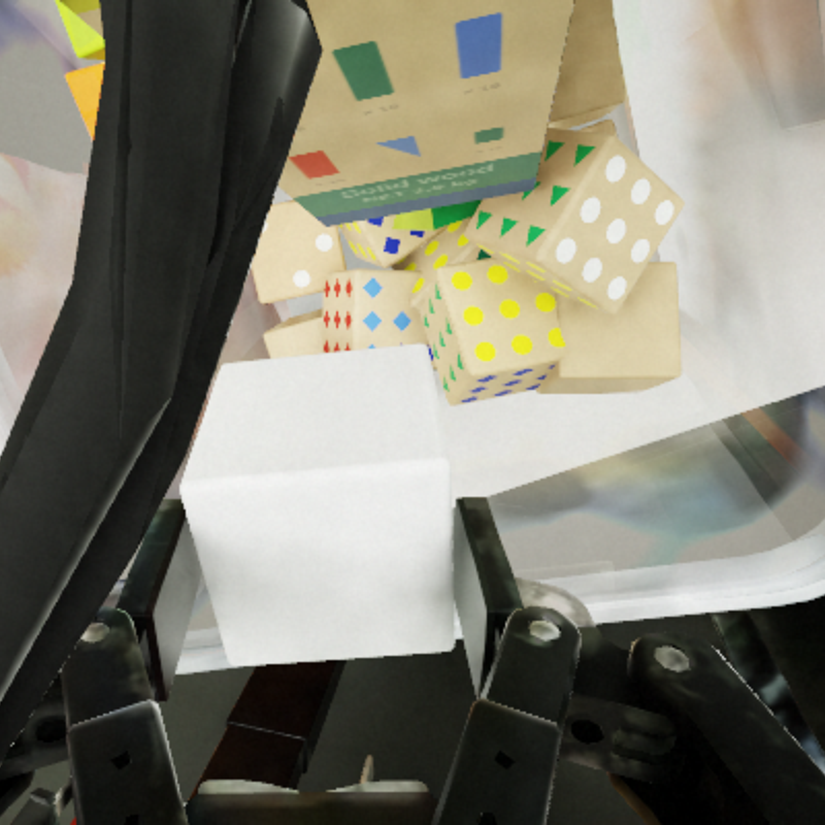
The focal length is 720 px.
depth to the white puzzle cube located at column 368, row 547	14.9 cm
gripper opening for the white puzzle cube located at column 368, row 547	5.3 cm
